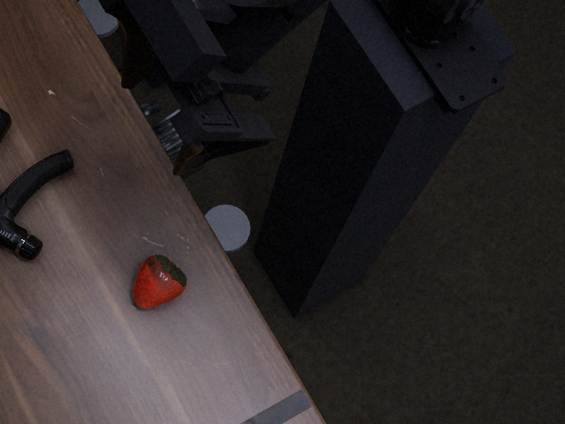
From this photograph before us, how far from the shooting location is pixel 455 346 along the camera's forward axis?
74.39 inches

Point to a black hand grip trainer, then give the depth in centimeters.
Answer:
(29, 179), 96.5 centimeters

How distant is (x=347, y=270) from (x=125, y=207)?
2.570 ft

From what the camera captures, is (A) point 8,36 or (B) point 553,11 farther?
(B) point 553,11

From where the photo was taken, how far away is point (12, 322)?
0.94 m

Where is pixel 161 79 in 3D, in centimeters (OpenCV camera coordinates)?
(-22.2, -24.3, 196.2)

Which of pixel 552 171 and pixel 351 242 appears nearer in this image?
pixel 351 242

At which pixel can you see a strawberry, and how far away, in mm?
(157, 283), 929 mm

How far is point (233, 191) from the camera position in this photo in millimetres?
1938

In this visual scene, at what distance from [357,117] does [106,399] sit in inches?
16.97

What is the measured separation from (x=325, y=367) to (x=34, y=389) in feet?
3.19

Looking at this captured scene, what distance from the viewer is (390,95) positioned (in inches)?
42.20

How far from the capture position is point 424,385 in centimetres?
186.0

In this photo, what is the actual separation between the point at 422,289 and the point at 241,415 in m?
1.02

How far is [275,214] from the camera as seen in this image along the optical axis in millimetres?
1653

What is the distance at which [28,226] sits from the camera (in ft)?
3.20

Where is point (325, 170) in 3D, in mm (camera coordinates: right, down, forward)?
(54, -52, 1354)

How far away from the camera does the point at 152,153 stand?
1.01 m

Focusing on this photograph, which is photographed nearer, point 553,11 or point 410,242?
point 410,242
